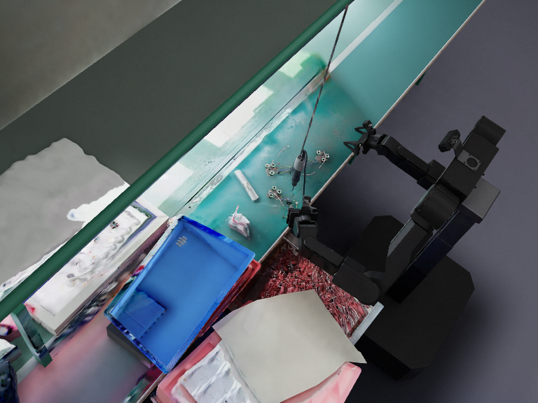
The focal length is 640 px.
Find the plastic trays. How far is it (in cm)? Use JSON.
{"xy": [170, 390], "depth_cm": 190.1}
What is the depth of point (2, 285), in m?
1.526
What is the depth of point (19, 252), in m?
1.571
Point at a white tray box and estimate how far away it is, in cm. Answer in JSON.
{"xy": [110, 275], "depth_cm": 209.9}
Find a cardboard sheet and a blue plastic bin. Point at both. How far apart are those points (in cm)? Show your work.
Cardboard sheet: pixel (286, 364), depth ≈ 203.7 cm
Blue plastic bin: pixel (155, 319), depth ≈ 205.6 cm
Offset across the image ≈ 44.2 cm
Depth offset = 205.6 - 203.7 = 1.9 cm
Distance = √(offset across the image² + depth offset²) = √(44.2² + 1.9²) = 44.2 cm
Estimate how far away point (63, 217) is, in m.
1.679
